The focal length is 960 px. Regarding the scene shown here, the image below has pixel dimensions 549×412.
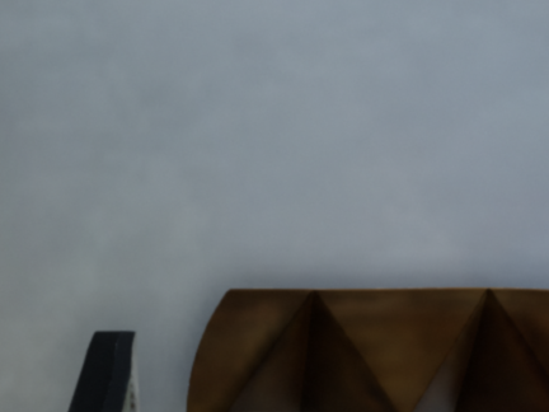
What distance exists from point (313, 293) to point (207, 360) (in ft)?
0.071

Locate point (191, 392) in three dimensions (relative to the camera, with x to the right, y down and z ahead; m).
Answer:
(-0.014, 0.032, 0.161)

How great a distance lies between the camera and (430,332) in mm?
166

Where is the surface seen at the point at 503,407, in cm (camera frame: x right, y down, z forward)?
(4.1, 3.6, 17.7)

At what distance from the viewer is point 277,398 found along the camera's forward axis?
0.174m

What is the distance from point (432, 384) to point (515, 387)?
0.055 ft

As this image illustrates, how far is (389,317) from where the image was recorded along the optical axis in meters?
0.166

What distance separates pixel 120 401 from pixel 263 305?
0.042 metres

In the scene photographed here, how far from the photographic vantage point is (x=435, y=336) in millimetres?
166

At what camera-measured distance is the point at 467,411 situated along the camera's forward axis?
184 mm

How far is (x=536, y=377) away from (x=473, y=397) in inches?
0.67

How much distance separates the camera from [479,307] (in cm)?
16.8

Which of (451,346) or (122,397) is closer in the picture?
(122,397)

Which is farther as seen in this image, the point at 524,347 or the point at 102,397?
the point at 524,347

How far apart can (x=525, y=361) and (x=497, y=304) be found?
1.1 cm

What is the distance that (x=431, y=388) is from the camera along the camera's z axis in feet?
0.547

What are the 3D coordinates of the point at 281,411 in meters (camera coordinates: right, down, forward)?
(0.001, 0.038, 0.178)

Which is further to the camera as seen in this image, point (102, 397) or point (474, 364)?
point (474, 364)

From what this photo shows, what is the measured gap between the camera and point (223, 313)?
16.4cm

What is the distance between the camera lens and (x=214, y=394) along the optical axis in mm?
161
